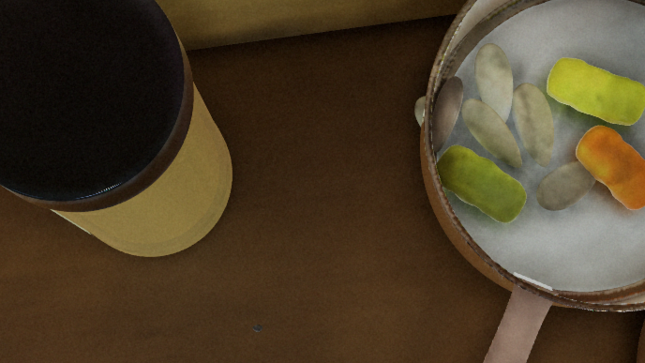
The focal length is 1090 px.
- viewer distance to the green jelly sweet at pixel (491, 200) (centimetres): 26.4
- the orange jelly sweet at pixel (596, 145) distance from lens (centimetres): 26.1
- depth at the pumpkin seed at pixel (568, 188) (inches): 10.5
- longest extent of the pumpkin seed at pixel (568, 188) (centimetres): 1.4
